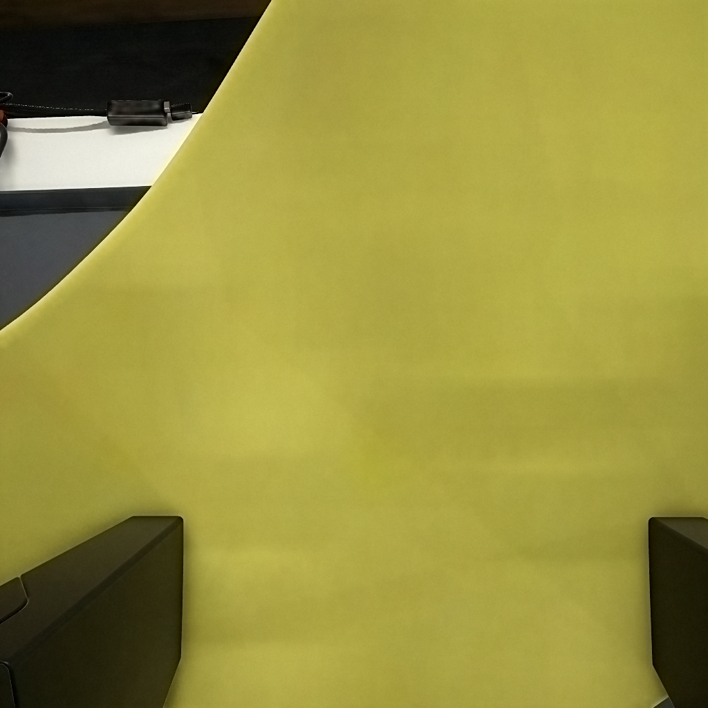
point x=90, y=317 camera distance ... 9.3 cm
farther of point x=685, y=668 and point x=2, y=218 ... Point x=2, y=218
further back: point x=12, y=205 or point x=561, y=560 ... Point x=12, y=205
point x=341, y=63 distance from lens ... 9.2 cm
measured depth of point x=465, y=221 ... 9.2 cm
